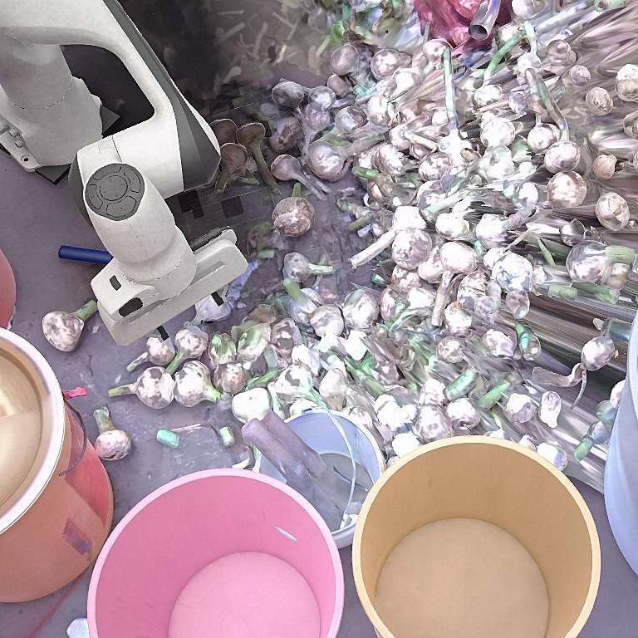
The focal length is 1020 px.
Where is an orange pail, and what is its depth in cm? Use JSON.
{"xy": [421, 557], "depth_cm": 147.8}
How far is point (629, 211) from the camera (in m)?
1.45
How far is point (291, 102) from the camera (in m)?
1.81
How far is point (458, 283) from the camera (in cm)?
149.9
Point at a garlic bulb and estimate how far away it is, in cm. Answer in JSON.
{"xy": [553, 159], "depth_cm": 142.0}
